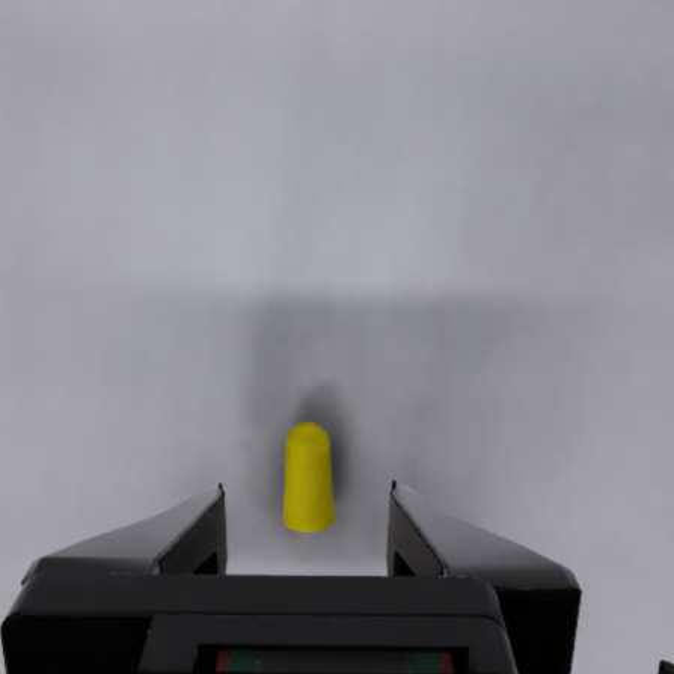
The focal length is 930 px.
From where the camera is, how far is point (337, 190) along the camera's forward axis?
0.207 metres

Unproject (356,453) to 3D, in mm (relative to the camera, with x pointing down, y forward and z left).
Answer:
(28, 226, -5)

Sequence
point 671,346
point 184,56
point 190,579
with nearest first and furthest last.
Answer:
point 190,579 → point 184,56 → point 671,346

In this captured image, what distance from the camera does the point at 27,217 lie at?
0.682 ft

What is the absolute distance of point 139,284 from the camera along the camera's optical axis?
0.697 ft

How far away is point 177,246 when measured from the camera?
8.28 inches

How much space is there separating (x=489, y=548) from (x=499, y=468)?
0.262 feet

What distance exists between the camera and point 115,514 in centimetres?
22.9

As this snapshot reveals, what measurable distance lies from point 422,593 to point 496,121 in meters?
0.114

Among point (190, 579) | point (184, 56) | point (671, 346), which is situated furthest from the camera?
point (671, 346)

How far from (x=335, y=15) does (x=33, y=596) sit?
13.2cm

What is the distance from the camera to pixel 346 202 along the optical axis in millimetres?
208

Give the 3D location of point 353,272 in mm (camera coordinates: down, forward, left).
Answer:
(-15, 213, -4)

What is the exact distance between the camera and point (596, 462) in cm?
22.7

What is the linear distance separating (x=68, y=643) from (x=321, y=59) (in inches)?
5.10

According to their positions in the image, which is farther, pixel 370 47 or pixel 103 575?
pixel 370 47

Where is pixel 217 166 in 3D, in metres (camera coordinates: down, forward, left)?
(-0.038, 0.205, 0.026)

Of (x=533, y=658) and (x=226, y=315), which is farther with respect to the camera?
(x=226, y=315)

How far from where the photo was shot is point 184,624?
0.397ft

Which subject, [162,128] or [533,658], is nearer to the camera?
[533,658]

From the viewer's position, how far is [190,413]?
8.74 inches
